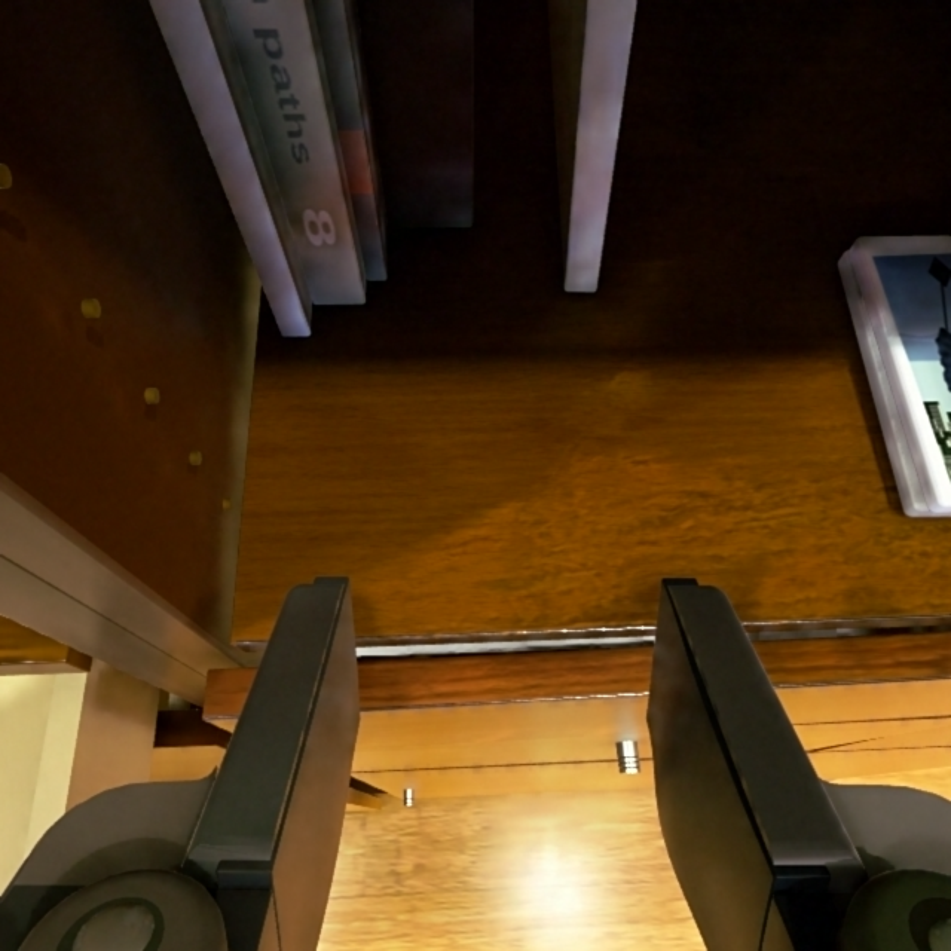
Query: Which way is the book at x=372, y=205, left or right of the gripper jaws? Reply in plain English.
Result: Left, as far as I can tell.
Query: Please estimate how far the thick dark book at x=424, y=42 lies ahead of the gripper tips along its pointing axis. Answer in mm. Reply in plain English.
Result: Close to 187 mm.
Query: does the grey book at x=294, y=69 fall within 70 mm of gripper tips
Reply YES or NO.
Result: NO.
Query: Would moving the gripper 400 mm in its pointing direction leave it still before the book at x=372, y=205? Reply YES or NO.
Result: NO.
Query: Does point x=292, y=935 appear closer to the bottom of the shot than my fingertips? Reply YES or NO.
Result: YES.
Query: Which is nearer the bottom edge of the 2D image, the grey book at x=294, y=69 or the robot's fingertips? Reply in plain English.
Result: The robot's fingertips are closer to the bottom edge than the grey book at x=294, y=69.
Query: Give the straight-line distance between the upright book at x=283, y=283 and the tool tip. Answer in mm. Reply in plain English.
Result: 192 mm in a straight line.
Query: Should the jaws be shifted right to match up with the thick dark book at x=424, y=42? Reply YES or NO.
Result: NO.
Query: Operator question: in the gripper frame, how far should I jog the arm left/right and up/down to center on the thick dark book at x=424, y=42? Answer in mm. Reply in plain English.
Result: Go 19 mm to the left and 81 mm up.
